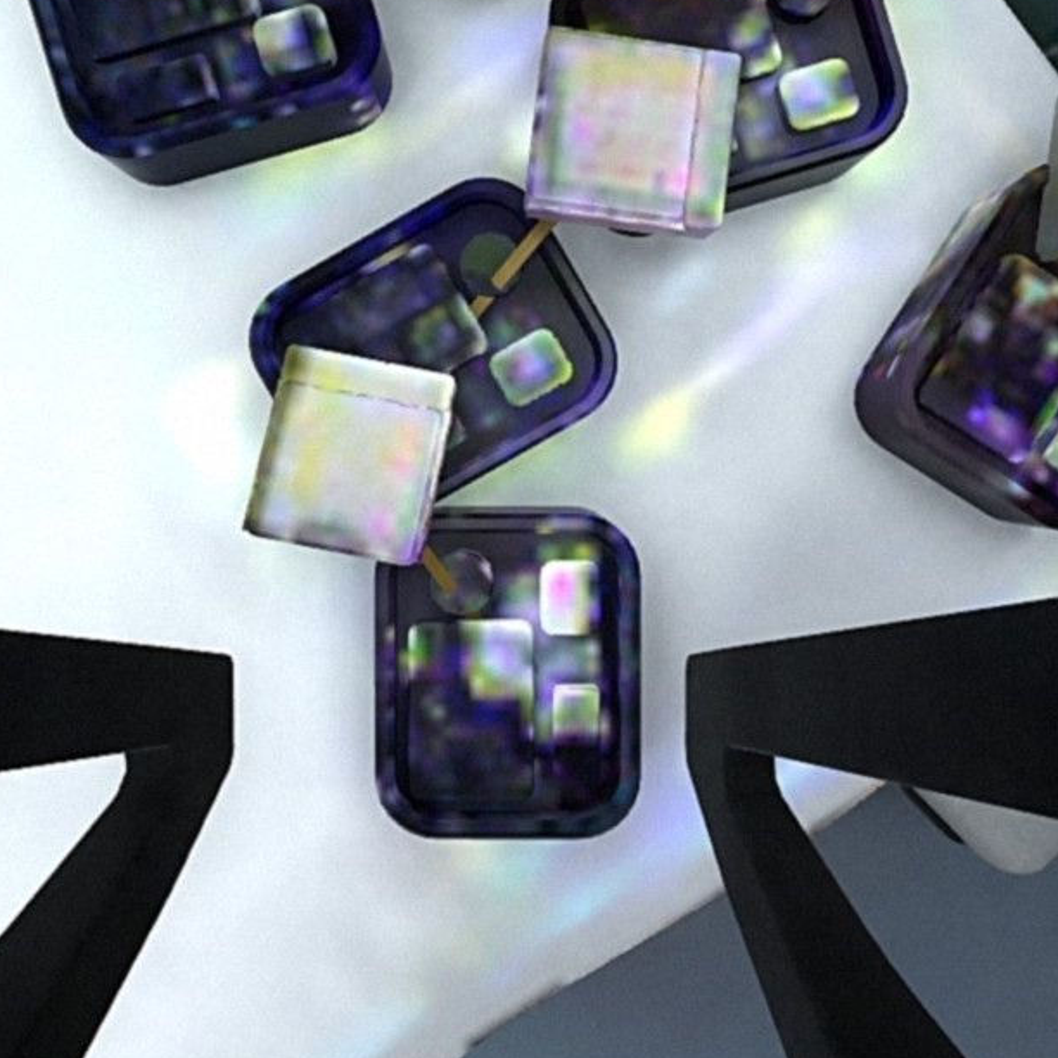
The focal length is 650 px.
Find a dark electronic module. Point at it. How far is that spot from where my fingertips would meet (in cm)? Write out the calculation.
Where the fingertips would meet: pixel (459, 707), depth: about 8.6 cm
Dark electronic module: pixel (529, 751), depth: about 9.7 cm
Ahead = object depth - fingertip depth = 9.7 - 8.6 = 1.1 cm
Right of the fingertips: about 1.0 cm
Down from the fingertips: about 1.1 cm
Total distance = sqrt(ahead^2 + right^2 + down^2) = sqrt(1.1^2 + 1.0^2 + 1.1^2) = 1.8 cm
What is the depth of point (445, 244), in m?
0.099
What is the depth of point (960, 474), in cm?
9.8
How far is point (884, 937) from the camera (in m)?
0.852
